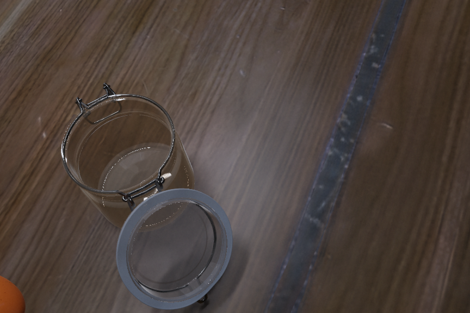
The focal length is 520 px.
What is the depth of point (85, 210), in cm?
41.6
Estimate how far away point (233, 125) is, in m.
0.440
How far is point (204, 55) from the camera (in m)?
0.480
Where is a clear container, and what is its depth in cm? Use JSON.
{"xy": [117, 169], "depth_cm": 42.7}
